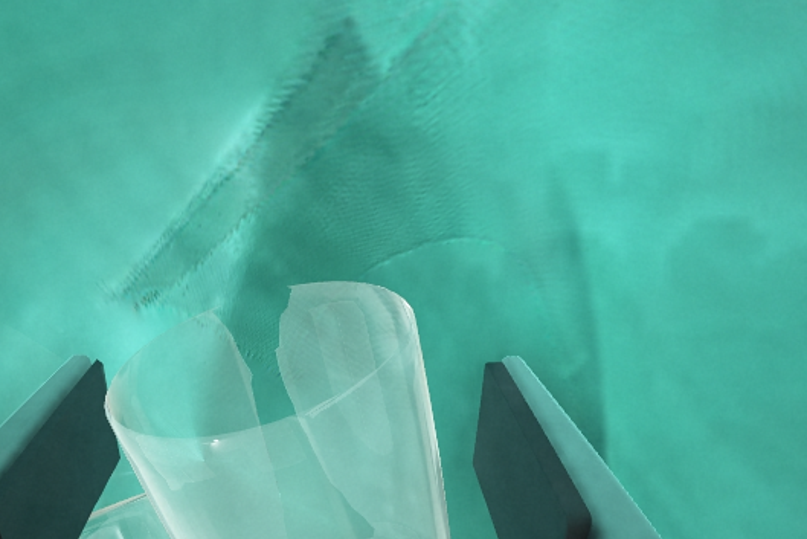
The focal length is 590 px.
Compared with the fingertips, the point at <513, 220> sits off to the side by 1.5 inches to the right.
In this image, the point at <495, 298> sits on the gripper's right.
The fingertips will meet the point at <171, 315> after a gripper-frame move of 1.1 inches to the left, 0.4 inches up and 0.9 inches forward.
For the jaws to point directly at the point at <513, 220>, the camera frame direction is up.
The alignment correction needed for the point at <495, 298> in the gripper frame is 1.6 inches to the right and 0.6 inches up.
